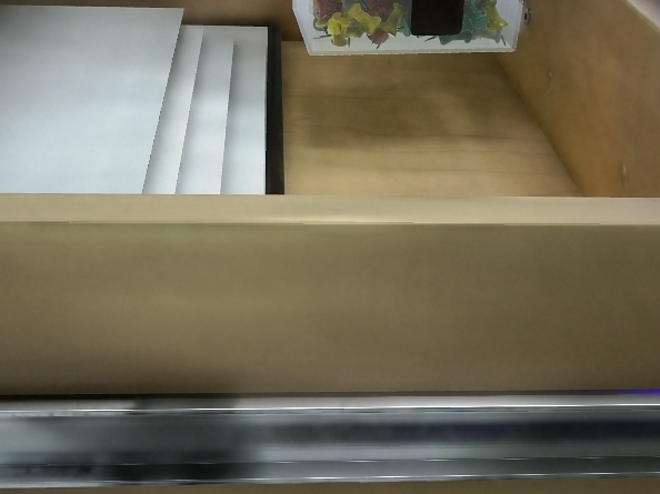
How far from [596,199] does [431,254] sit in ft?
0.13

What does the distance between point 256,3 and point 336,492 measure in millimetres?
350

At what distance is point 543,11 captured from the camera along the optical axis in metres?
0.43

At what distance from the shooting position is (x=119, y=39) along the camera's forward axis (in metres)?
0.42

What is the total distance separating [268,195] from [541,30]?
28.0 cm

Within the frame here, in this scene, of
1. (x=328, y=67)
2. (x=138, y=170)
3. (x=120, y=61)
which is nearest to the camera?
(x=138, y=170)

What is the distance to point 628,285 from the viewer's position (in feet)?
0.65

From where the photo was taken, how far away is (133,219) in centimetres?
18.4

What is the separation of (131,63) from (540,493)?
26.1 cm

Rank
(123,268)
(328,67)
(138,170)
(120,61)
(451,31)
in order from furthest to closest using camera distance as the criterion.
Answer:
(328,67) > (120,61) > (451,31) > (138,170) > (123,268)

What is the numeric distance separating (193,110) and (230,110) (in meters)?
0.02

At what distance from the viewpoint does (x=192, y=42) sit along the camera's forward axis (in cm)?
44.9

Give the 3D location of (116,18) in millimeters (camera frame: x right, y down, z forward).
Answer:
(-106, -114, 451)

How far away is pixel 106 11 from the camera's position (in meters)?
0.46

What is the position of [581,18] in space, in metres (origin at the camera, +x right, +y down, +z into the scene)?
(0.105, -0.096, 0.378)

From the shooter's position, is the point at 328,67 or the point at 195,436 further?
the point at 328,67

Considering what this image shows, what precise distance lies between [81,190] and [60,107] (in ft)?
0.23

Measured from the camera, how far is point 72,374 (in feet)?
0.67

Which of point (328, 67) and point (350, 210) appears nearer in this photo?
point (350, 210)

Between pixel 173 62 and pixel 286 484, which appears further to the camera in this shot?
pixel 173 62

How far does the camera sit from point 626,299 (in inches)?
7.91

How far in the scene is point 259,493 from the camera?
0.744 feet

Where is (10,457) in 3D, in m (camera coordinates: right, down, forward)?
(-0.075, 0.050, 0.215)
